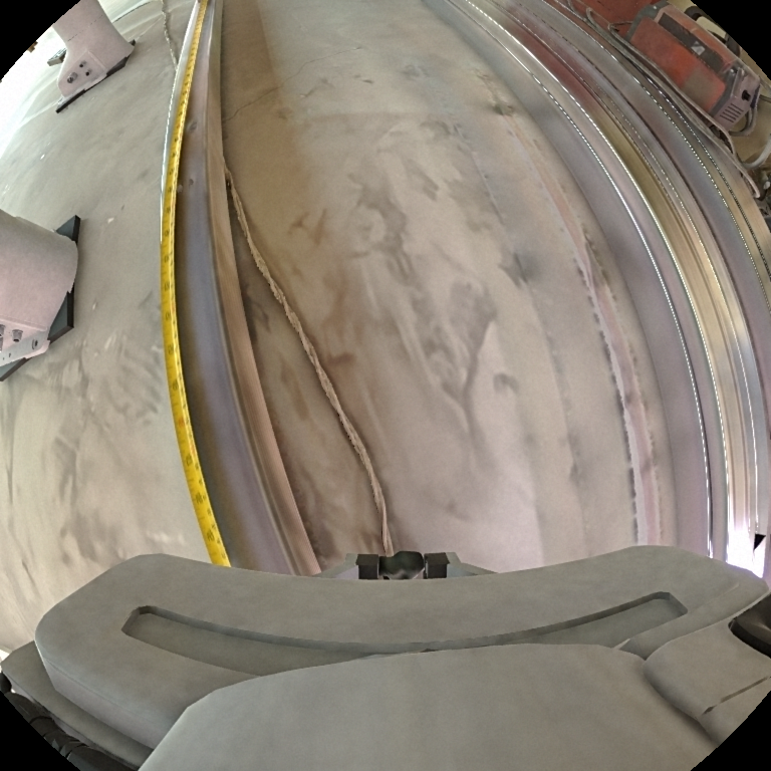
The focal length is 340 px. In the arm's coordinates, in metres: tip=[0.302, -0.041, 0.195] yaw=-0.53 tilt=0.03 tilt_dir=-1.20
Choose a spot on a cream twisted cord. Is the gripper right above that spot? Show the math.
Cream twisted cord: at (376, 496)
Going straight down, the gripper lands at: (390, 505)
Gap right in the image ≈ -0.012 m
Gap up in the image ≈ 0.010 m
Image right, in the arm's axes = (cos(yaw), sin(yaw)) = (cos(-0.53), sin(-0.53)) = (0.863, -0.506)
Image up, in the arm's axes = (-sin(yaw), cos(yaw)) = (0.506, 0.863)
Move = gap right × image right + gap up × image up = -0.012 × (0.863, -0.506) + 0.010 × (0.506, 0.863) = (-0.005, 0.015) m
New position = tip + move = (0.302, -0.041) + (-0.005, 0.015) = (0.297, -0.026) m
Distance to move = √((-0.005)² + 0.015²) = 0.016 m
Lined up (within 0.02 m)? 0.016 < 0.02, so yes
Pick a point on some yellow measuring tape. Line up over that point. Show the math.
Yellow measuring tape: at (168, 257)
Going straight down, the gripper lands at: (390, 505)
Gap right in the image ≈ -0.173 m
Gap up in the image ≈ 0.191 m
Image right, in the arm's axes = (cos(yaw), sin(yaw)) = (cos(-0.53), sin(-0.53)) = (0.863, -0.506)
Image up, in the arm's axes = (-sin(yaw), cos(yaw)) = (0.506, 0.863)
Move = gap right × image right + gap up × image up = -0.173 × (0.863, -0.506) + 0.191 × (0.506, 0.863) = (-0.053, 0.252) m
New position = tip + move = (0.302, -0.041) + (-0.053, 0.252) = (0.249, 0.211) m
Distance to move = √((-0.053)² + 0.252²) = 0.258 m
Lined up already (within 0.02 m)? 0.258 ≥ 0.02, so no
